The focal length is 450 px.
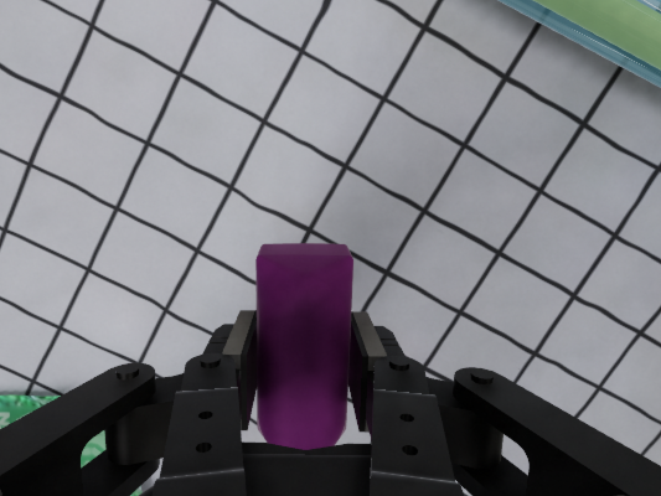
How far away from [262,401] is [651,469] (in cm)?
9.2

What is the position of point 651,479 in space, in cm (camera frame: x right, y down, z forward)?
(5.1, 3.7, 7.7)

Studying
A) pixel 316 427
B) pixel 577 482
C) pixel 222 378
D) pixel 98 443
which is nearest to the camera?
pixel 577 482

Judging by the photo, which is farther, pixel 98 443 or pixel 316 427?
pixel 98 443

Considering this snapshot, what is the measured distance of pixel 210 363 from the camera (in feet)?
0.35

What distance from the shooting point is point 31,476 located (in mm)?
74

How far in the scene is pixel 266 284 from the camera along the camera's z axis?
132mm

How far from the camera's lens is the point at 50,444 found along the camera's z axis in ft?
0.25

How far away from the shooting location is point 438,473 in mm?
68

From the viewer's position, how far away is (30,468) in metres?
0.07

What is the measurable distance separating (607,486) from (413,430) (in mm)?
31

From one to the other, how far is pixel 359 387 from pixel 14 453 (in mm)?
80

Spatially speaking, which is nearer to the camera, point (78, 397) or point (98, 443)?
point (78, 397)

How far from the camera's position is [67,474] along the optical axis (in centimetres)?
8.1

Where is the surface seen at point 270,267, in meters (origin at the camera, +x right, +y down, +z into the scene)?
(-0.019, 0.006, 0.135)

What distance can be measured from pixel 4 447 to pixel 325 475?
0.184 ft

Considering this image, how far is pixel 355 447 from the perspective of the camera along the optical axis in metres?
0.08

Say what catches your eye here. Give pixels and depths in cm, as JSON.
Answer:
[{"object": "purple toy block", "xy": [313, 357], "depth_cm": 12.7}]
